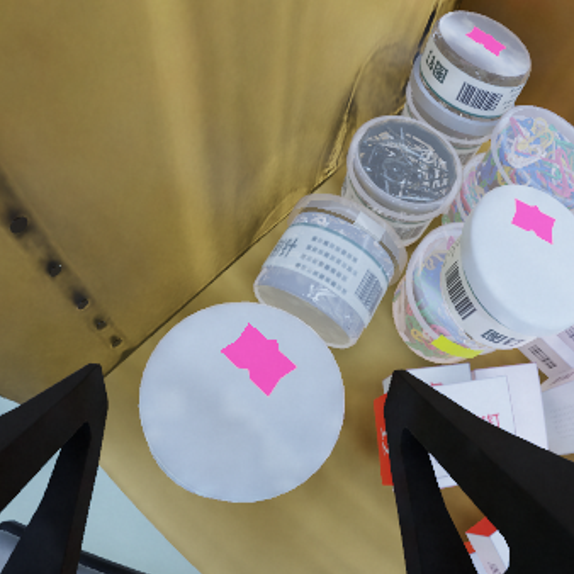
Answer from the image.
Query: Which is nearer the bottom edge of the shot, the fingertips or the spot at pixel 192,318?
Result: the fingertips
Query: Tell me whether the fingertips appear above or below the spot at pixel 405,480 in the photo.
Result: above
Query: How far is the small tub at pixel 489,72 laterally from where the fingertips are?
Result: right by 10.6 centimeters
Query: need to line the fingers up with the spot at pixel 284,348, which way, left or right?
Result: right
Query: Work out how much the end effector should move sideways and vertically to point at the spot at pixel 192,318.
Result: left by 1.6 centimeters, up by 0.2 centimeters
